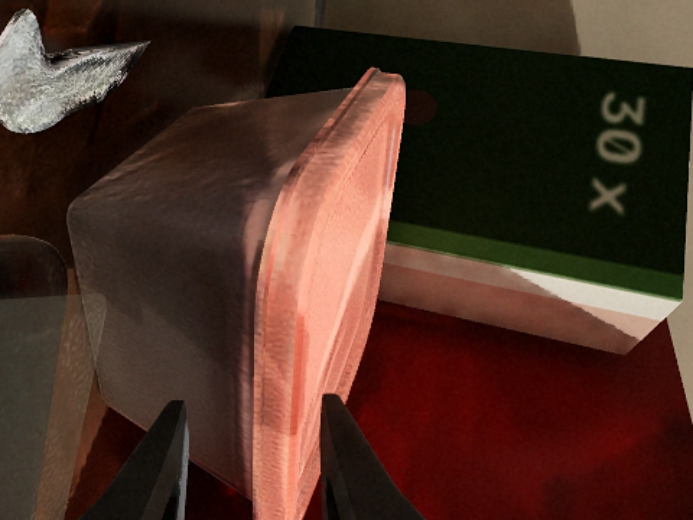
Query: How far are the gripper fingertips from the crumpled white scrap, in m? Answer in a sentence.
Result: That's about 0.081m.
Query: How far are the gripper fingertips from the point at (121, 78), in m? Answer in a sentence.
Result: That's about 0.077m.
Query: How far are the gripper fingertips from the point at (224, 301), in m? Answer in a sentence.
Result: That's about 0.026m.
